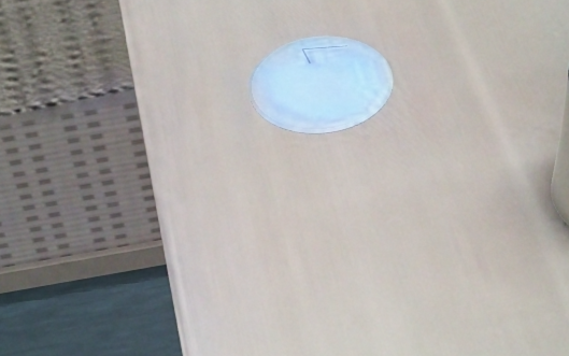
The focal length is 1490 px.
Range to pixel [24, 86]? -> Roughly 146.9 centimeters.
Depth reading at pixel [415, 273]? -> Around 71.2 centimeters.
Need the closer of pixel [459, 321] and the pale blue round disc seen at [312, 86] to the camera. -> Pixel [459, 321].
What is the distance between the camera and pixel [65, 205]? -> 159.3 centimeters, roughly.
Report the depth value at pixel [166, 228]. -> Estimated at 74.7 centimeters.
quick q: pixel [224, 134] under 200 centimeters from the cam? (yes/no) -> yes
